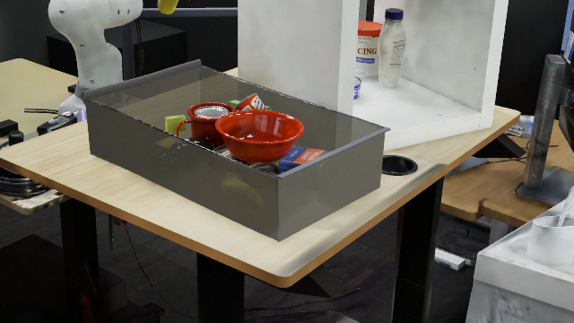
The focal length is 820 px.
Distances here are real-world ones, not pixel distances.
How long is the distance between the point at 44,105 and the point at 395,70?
1.144m

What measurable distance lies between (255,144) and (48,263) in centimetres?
157.1

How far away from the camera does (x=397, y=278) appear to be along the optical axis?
2098mm

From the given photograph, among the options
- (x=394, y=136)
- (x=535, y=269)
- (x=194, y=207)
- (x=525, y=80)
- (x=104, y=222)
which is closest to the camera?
(x=535, y=269)

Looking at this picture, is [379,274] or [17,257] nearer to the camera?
[17,257]

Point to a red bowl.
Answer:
[239, 132]

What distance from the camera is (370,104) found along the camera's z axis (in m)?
1.754

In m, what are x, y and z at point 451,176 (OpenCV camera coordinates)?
(0.453, 0.041, 2.256)

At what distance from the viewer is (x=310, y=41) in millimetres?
1551

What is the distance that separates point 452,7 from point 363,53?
0.242 m

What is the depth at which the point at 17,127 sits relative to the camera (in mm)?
2241

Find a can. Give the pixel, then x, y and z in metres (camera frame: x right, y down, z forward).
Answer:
(211,113), at (-0.146, -0.092, 1.572)

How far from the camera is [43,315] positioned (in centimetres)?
247.4

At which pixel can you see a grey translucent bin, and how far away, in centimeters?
(266, 203), 126.6 centimeters

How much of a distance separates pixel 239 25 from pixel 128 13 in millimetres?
402

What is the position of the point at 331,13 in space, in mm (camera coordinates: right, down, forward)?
(80, -267, 1474)

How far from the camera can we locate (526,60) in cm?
219.0

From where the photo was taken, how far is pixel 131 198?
140.2cm

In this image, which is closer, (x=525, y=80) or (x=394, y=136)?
(x=394, y=136)

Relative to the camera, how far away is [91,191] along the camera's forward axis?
1.423 meters
